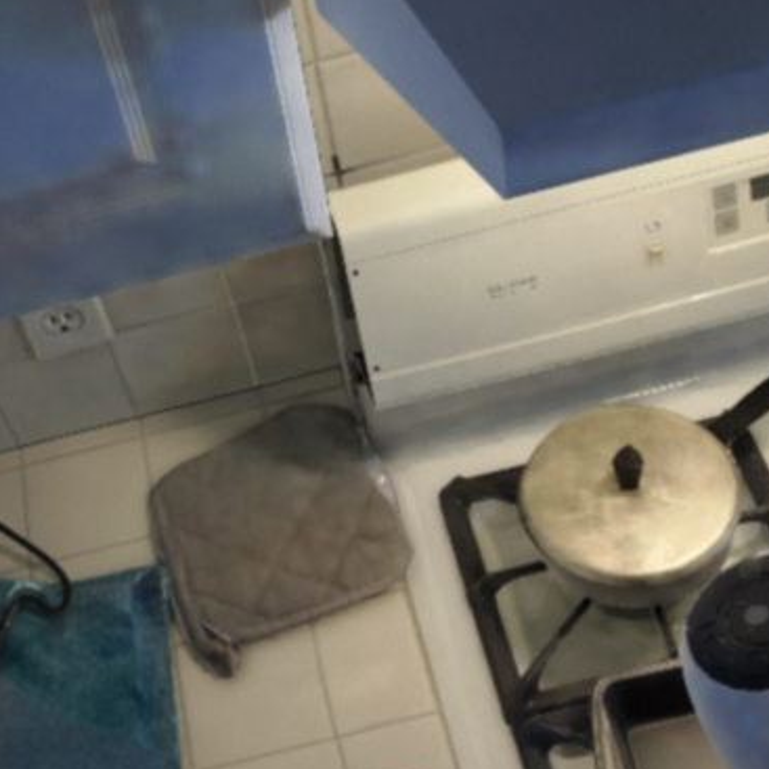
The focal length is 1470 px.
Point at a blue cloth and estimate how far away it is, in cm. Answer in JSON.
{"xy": [99, 682], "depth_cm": 115.9}
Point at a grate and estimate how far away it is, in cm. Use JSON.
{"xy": [478, 589], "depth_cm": 116.3}
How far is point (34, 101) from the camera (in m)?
0.685
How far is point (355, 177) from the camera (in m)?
1.164
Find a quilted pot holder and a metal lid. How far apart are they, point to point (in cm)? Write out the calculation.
Quilted pot holder: at (283, 493), depth ~ 124.0 cm
Metal lid: at (640, 459), depth ~ 107.1 cm
Difference across the image ~ 26.3 cm
Depth difference = 124.0 - 107.1 = 16.9 cm
Straight-line distance = sqrt(difference across the image**2 + depth difference**2) = sqrt(26.3**2 + 16.9**2) = 31.3 cm
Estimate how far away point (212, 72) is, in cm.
69.2
